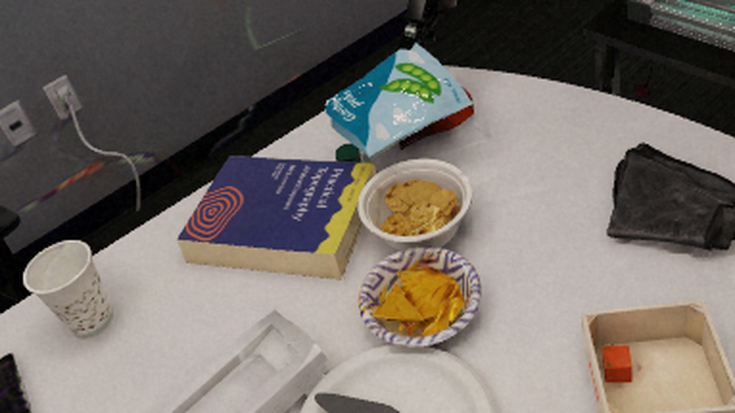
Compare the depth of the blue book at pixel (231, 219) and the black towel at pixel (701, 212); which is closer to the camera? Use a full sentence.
In the depth comparison of the blue book at pixel (231, 219) and the black towel at pixel (701, 212), the closer one is the black towel.
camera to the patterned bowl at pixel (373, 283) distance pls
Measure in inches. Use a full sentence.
Measured from the camera, the patterned bowl at pixel (373, 283) is 40.5 inches away.
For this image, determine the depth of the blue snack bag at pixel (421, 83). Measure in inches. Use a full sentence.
The camera sees the blue snack bag at pixel (421, 83) at a depth of 45.8 inches.
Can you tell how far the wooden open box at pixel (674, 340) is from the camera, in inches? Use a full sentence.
The depth at the wooden open box at pixel (674, 340) is 36.0 inches.
